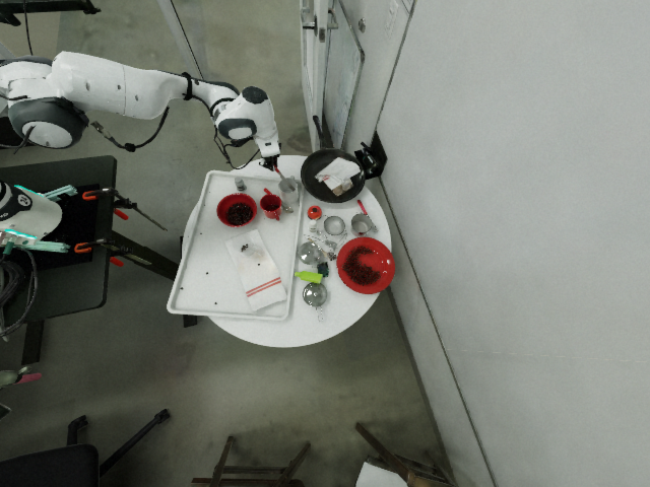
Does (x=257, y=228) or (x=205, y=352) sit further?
(x=205, y=352)

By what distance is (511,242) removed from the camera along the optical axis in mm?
685

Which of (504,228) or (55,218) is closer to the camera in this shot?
(504,228)

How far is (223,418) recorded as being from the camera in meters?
1.519

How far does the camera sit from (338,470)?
1447 mm

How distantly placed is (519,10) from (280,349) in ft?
5.859

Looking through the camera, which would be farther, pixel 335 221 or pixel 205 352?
pixel 205 352

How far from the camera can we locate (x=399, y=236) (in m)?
1.416

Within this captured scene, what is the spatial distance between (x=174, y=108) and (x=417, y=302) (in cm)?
251.9

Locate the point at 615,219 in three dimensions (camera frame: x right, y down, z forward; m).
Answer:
(0.554, -0.045, 0.444)

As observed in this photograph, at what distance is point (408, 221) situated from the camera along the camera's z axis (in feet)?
4.119

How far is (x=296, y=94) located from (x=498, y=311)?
8.107 ft

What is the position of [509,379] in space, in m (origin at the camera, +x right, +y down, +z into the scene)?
(0.615, 0.452, 0.802)

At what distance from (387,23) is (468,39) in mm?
540

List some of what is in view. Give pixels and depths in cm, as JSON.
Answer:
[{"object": "white napkin", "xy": [266, 290], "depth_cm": 105.3}, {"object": "red plate", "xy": [382, 262], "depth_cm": 113.2}, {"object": "office chair", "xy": [67, 468], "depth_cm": 107.1}, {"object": "black frying pan", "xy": [315, 160], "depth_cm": 128.8}, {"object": "clear plastic container", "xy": [238, 239], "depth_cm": 107.4}]

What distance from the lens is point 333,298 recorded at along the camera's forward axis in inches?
42.06

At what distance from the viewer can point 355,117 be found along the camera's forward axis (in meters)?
1.688

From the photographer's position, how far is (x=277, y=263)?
110.6 cm
